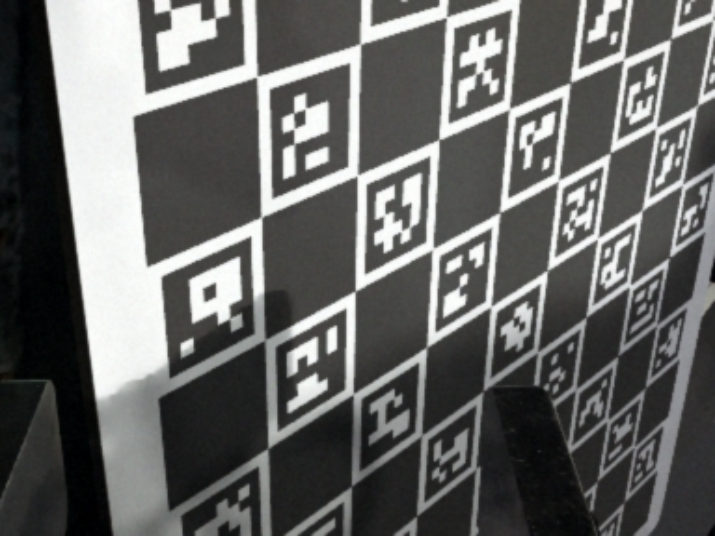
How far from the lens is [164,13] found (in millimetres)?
117

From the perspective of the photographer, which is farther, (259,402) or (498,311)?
(498,311)

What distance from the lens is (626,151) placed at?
8.74 inches

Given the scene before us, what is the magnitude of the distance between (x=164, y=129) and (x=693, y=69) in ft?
0.497

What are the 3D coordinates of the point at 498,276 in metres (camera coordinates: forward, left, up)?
(0.197, -0.027, -0.002)

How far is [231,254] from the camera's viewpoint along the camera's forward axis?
139mm

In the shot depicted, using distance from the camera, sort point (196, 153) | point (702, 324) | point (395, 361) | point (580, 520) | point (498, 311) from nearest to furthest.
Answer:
1. point (580, 520)
2. point (196, 153)
3. point (395, 361)
4. point (498, 311)
5. point (702, 324)

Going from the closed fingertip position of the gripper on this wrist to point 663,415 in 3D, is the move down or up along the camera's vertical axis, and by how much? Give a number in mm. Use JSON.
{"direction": "down", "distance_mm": 22}

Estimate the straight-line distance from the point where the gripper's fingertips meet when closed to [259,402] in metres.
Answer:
0.032

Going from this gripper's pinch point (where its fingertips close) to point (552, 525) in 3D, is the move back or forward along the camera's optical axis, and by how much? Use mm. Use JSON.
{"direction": "back", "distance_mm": 28}

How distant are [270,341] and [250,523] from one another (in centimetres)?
3.2

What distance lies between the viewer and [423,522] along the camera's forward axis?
0.684 ft

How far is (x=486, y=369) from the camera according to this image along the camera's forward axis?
207 mm

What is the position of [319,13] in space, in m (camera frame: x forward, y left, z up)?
(0.136, 0.005, 0.034)

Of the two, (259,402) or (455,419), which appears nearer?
(259,402)

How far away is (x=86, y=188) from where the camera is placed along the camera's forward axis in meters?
0.117

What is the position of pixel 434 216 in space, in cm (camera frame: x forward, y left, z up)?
(17.4, -1.3, 0.9)

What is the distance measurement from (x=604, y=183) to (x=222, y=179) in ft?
0.365

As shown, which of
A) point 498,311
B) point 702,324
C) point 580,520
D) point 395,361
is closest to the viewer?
point 580,520

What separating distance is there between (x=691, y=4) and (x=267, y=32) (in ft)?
0.414

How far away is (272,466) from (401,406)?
0.033 metres

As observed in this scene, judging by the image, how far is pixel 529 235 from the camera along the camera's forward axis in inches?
7.94

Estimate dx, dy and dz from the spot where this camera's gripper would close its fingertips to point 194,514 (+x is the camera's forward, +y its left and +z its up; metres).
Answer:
(0.028, 0.014, -0.016)

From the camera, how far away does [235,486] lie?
6.17 inches

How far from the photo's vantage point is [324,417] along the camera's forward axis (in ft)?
0.554

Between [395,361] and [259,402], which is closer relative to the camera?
[259,402]

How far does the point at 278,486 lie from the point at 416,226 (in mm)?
48
